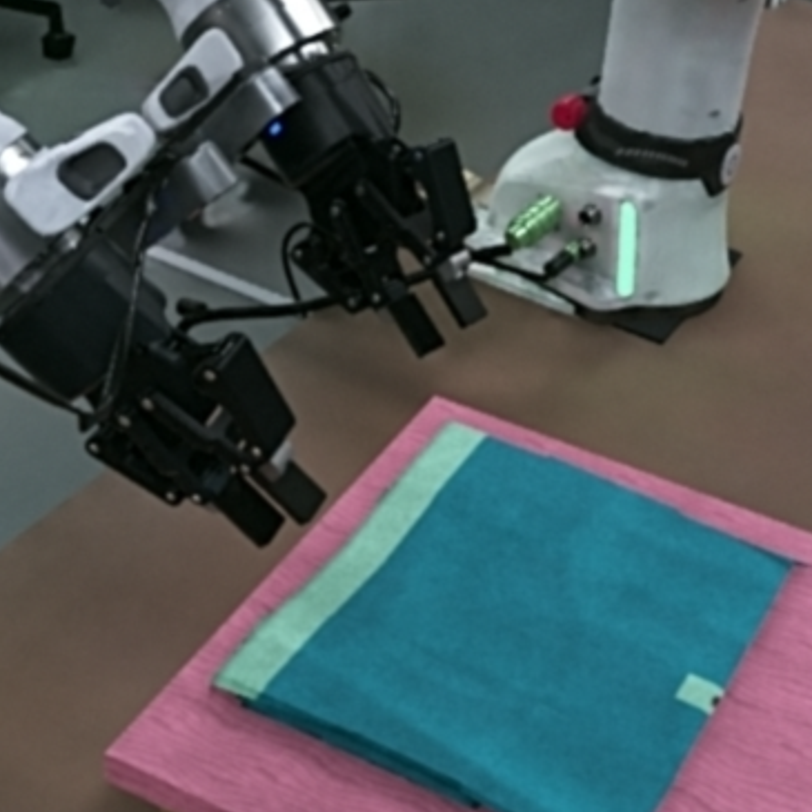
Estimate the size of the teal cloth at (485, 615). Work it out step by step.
Actual span ~ 22.9 cm
Edges: (342, 547), (707, 722)
Apparent span = sqrt((707 - 342)**2 + (722 - 547)**2) = 405 px
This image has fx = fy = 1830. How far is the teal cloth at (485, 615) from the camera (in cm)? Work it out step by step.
Distance = focal length * actual span / apparent span = 1830 * 22.9 / 405 = 103.5 cm
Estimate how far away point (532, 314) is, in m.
1.451
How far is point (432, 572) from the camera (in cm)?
103.1
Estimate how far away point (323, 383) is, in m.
1.348
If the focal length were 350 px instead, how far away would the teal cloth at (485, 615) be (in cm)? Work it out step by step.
Distance = focal length * actual span / apparent span = 350 * 22.9 / 405 = 19.8 cm
